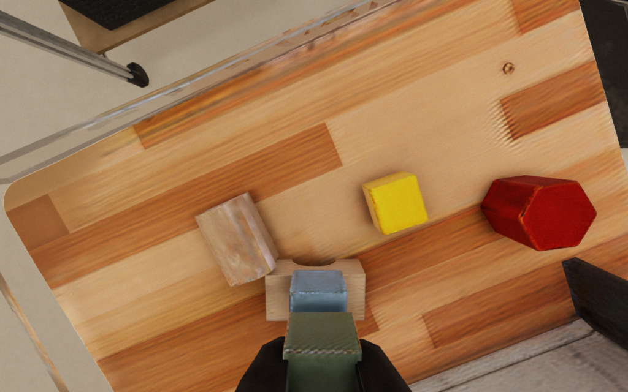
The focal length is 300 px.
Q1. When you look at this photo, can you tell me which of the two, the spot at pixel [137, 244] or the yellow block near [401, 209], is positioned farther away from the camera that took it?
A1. the spot at pixel [137, 244]

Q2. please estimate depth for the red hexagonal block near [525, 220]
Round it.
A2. 0.17 meters

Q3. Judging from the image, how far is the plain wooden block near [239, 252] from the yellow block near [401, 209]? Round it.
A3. 0.10 meters

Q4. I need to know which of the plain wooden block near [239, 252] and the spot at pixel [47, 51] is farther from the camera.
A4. the spot at pixel [47, 51]

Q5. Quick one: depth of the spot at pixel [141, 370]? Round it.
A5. 0.22 meters

